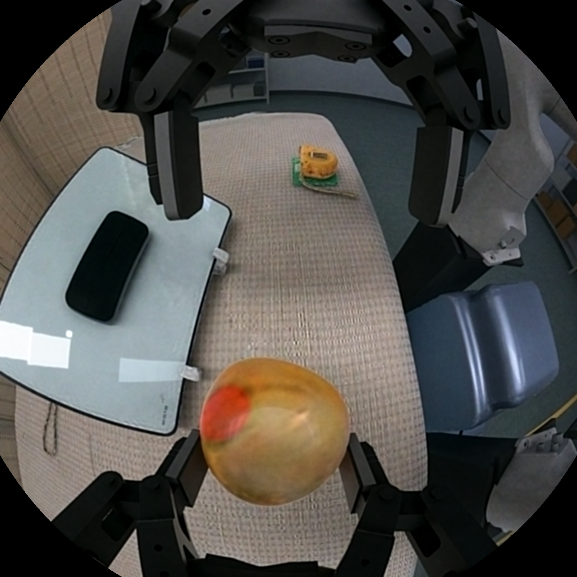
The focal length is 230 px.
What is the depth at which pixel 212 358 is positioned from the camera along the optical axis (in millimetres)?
249

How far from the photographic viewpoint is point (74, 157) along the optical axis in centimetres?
48.3

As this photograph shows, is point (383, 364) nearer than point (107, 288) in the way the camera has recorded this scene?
No

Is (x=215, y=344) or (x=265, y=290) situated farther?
(x=265, y=290)

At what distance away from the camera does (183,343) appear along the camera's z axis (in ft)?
0.706

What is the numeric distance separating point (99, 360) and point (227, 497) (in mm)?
199

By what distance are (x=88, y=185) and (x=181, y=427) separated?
0.302 m

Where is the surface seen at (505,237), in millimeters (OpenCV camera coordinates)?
(386, -90, 273)

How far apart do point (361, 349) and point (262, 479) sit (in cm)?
21.0

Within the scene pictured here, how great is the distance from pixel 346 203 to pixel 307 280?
165 millimetres

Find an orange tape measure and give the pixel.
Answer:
[313,162]

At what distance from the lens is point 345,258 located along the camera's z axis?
310mm

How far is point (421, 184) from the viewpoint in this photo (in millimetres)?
71

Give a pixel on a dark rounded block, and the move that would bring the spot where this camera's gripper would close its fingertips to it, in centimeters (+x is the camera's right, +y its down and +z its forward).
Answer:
(92,286), offset (-16.9, -8.2, 5.8)

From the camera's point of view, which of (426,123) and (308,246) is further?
(308,246)

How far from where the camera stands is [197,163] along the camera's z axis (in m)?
0.073

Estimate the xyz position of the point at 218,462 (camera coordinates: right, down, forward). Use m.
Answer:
(-0.028, 0.071, 0.072)

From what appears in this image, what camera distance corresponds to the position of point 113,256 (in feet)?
0.567

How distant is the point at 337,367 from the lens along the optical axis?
0.245m
